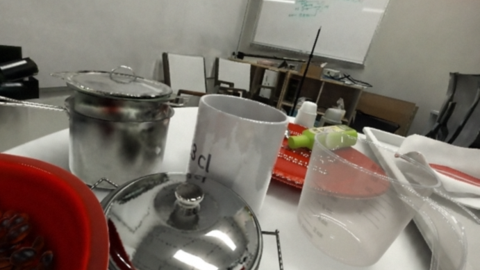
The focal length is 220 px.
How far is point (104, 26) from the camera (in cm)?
107.1
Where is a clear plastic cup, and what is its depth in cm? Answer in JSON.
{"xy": [383, 182], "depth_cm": 13.6}
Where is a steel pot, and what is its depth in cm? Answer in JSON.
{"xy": [123, 144], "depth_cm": 18.5}
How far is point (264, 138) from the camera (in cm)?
16.6
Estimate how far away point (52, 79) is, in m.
0.93
